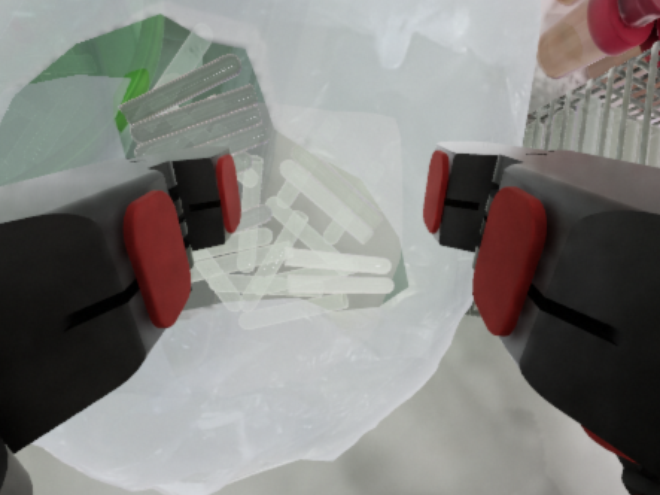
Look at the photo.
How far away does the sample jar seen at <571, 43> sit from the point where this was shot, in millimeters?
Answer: Estimated at 284 millimeters.
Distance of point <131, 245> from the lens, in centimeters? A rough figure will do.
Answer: 6 centimeters.
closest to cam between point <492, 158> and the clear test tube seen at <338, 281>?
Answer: The closer one is point <492, 158>.
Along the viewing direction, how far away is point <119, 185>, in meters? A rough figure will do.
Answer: Close to 0.07 meters.
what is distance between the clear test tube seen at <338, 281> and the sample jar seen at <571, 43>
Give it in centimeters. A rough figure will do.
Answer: Roughly 28 centimeters.
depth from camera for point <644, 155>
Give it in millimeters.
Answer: 160 millimeters or so.
